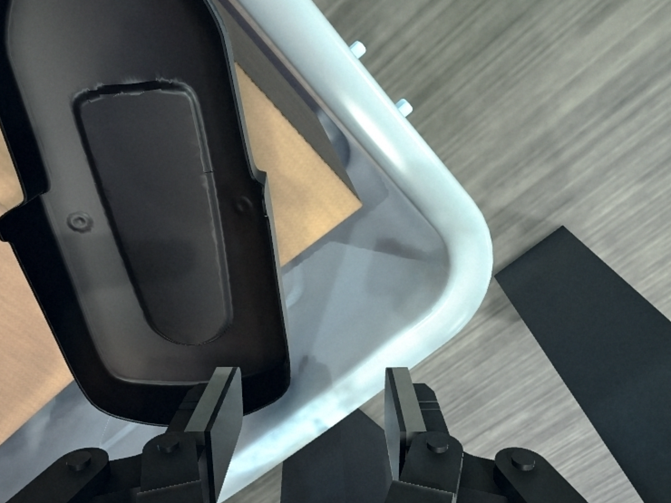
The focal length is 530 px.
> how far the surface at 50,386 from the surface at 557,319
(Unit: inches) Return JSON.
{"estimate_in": 24.4}
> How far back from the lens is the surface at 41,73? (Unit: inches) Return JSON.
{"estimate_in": 11.6}
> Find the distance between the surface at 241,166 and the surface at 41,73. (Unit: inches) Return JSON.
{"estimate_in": 4.7}
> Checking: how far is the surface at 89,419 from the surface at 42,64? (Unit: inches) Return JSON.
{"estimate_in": 17.5}
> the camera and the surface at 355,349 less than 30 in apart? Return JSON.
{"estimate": true}
